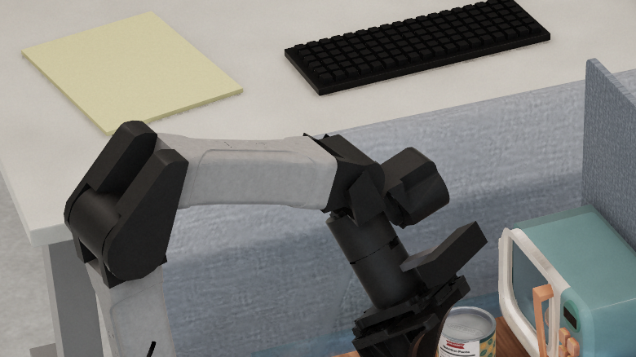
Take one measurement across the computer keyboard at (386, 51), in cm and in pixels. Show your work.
Actual size ≈ 35.7 cm
Opposite edges: (299, 72), (533, 17)
Size in pixels = √((533 − 299)² + (72 − 17)²) = 240 px
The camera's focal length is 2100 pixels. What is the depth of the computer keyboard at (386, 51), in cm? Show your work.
Distance from the camera = focal length × actual size ÷ size in pixels = 2100 × 35.7 ÷ 240 = 312.4 cm
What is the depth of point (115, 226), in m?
1.909
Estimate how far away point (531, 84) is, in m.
2.908
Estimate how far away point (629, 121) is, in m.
2.208
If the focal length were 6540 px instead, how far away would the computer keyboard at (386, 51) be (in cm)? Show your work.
Distance from the camera = focal length × actual size ÷ size in pixels = 6540 × 35.7 ÷ 240 = 972.8 cm
